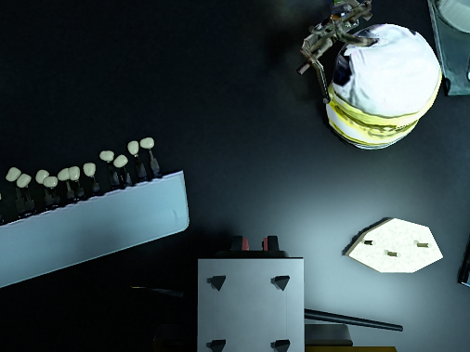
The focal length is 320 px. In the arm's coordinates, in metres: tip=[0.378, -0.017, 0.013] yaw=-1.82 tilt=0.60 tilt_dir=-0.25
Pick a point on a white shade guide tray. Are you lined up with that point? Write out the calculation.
White shade guide tray: at (114, 214)
Spot straight below the gripper: (256, 247)
Gap right in the picture ≈ -0.100 m
Gap up in the picture ≈ 0.023 m
Picture right, in the arm's axes = (cos(yaw), sin(yaw)) = (cos(-1.82), sin(-1.82)) = (-0.247, -0.969)
Picture up, in the arm's axes = (-sin(yaw), cos(yaw)) = (0.969, -0.247)
Move = gap right × picture right + gap up × picture up = -0.100 × (-0.247, -0.969) + 0.023 × (0.969, -0.247) = (0.047, 0.091) m
New position = tip + move = (0.378, -0.017) + (0.047, 0.091) = (0.425, 0.074) m
Length of the move = √(0.047² + 0.091²) = 0.102 m
Lined up (within 0.02 m)? 0.102 ≥ 0.02, so no
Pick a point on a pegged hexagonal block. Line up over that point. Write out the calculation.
Pegged hexagonal block: at (380, 241)
Spot straight below the gripper: (256, 247)
Gap right in the picture ≈ 0.084 m
Gap up in the picture ≈ 0.005 m
Picture right, in the arm's axes = (cos(yaw), sin(yaw)) = (cos(-1.82), sin(-1.82)) = (-0.247, -0.969)
Picture up, in the arm's axes = (-sin(yaw), cos(yaw)) = (0.969, -0.247)
Move = gap right × picture right + gap up × picture up = 0.084 × (-0.247, -0.969) + 0.005 × (0.969, -0.247) = (-0.016, -0.083) m
New position = tip + move = (0.378, -0.017) + (-0.016, -0.083) = (0.362, -0.100) m
Length of the move = √((-0.016)² + (-0.083)²) = 0.085 m
Lined up already (within 0.02 m)? 0.085 ≥ 0.02, so no
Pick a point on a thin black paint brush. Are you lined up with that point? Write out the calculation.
Thin black paint brush: at (324, 315)
Spot straight below the gripper: (256, 247)
Gap right in the picture ≈ 0.045 m
Gap up in the picture ≈ -0.043 m
Picture right, in the arm's axes = (cos(yaw), sin(yaw)) = (cos(-1.82), sin(-1.82)) = (-0.247, -0.969)
Picture up, in the arm's axes = (-sin(yaw), cos(yaw)) = (0.969, -0.247)
Move = gap right × picture right + gap up × picture up = 0.045 × (-0.247, -0.969) + (-0.043) × (0.969, -0.247) = (-0.053, -0.033) m
New position = tip + move = (0.378, -0.017) + (-0.053, -0.033) = (0.325, -0.050) m
Length of the move = √((-0.053)² + (-0.033)²) = 0.062 m
Lined up (within 0.02 m)? 0.062 ≥ 0.02, so no
